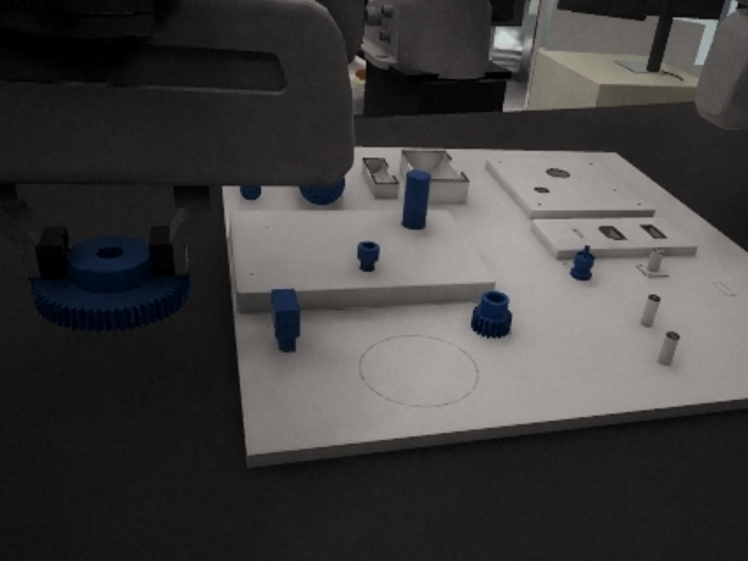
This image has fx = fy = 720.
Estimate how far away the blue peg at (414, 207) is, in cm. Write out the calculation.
Actual span ≈ 3.9 cm
Edges: (412, 229), (419, 170)
Apparent span = √((419 - 412)² + (229 - 170)²) = 59 px
Distance from the camera = focal length · actual span / apparent span = 720 · 3.9 / 59 = 47.6 cm
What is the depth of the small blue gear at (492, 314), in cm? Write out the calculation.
Actual span ≈ 2.8 cm
Edges: (488, 337), (497, 291)
Apparent span = √((497 - 488)² + (337 - 291)²) = 47 px
Distance from the camera = focal length · actual span / apparent span = 720 · 2.8 / 47 = 42.9 cm
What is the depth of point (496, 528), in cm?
30.0
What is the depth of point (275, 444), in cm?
31.3
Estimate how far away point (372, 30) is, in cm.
99.7
